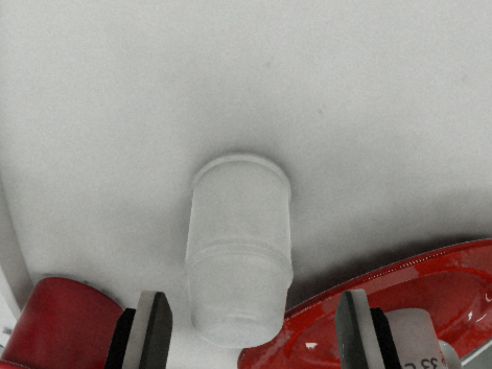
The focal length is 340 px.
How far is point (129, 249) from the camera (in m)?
0.176
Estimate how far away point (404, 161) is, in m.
0.147
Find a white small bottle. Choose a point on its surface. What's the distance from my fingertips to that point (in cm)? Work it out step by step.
Where the fingertips would meet: at (253, 293), depth ~ 10.8 cm
White small bottle: at (259, 277), depth ~ 9.7 cm
Ahead = object depth - fingertip depth = 9.7 - 10.8 = -1.1 cm
Right of the fingertips ~ 0.2 cm
Down from the fingertips ~ -1.1 cm
Total distance = sqrt(ahead**2 + right**2 + down**2) = sqrt((-1.1)**2 + 0.2**2 + (-1.1)**2) = 1.6 cm
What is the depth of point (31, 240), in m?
0.177
